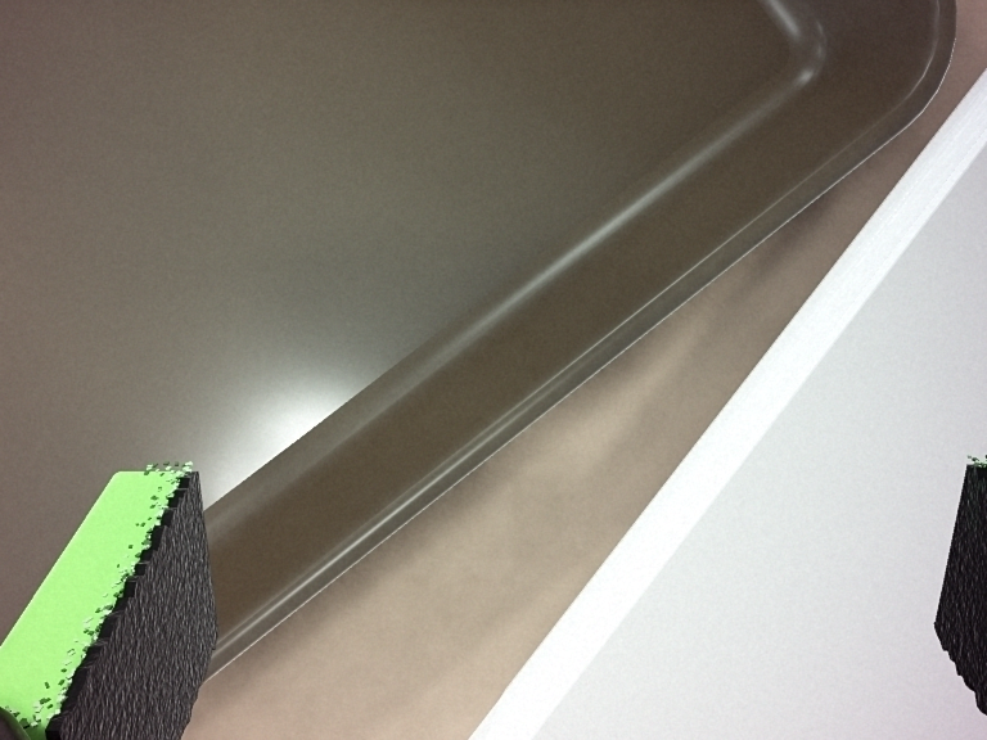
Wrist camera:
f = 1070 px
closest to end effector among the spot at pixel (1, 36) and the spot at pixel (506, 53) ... the spot at pixel (506, 53)
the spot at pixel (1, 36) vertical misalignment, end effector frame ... up by 42 millimeters
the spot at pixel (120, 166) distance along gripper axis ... 113 millimeters
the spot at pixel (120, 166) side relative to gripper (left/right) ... left
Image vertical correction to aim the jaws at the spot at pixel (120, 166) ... up
